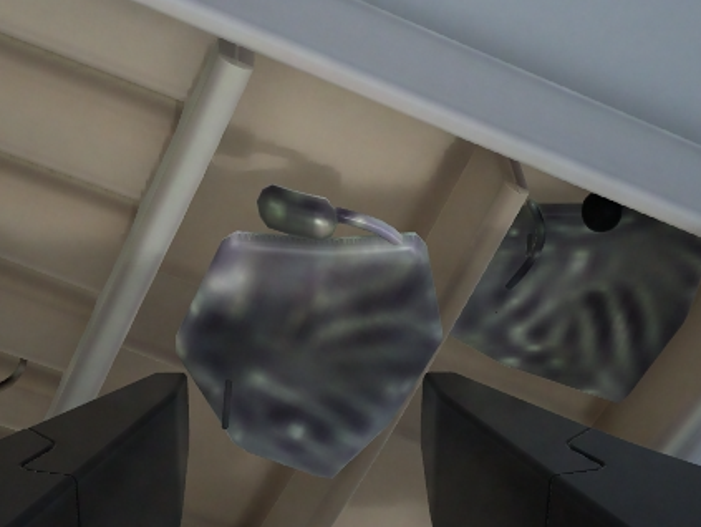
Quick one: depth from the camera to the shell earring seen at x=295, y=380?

15.2 cm

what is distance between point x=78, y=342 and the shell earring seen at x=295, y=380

4.0 cm

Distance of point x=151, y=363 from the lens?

19.5 cm

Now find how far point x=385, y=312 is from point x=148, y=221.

3.4 cm

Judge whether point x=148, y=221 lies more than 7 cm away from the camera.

yes

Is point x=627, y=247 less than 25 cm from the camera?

yes

